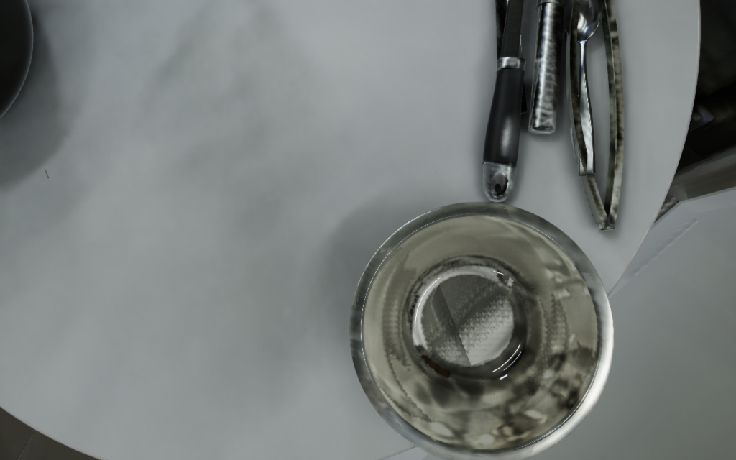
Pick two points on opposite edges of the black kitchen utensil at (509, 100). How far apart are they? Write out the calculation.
Physical span ≈ 2.5 cm
Edges: (492, 99), (521, 102)
Apparent span = √((521 - 492)² + (102 - 99)²) = 29 px
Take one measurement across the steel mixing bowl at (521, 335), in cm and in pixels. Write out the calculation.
Physical span ≈ 20.0 cm
Edges: (349, 330), (613, 330)
Apparent span = 613 - 349 = 264 px
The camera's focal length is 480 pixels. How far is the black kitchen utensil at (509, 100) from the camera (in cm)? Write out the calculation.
Depth = focal length × physical span / apparent span = 480 × 2.5 / 29 = 41.4 cm
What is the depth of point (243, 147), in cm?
48.6
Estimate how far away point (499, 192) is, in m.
0.443
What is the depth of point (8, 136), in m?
0.515
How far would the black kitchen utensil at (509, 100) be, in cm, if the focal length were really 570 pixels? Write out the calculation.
Depth = focal length × physical span / apparent span = 570 × 2.5 / 29 = 49.1 cm
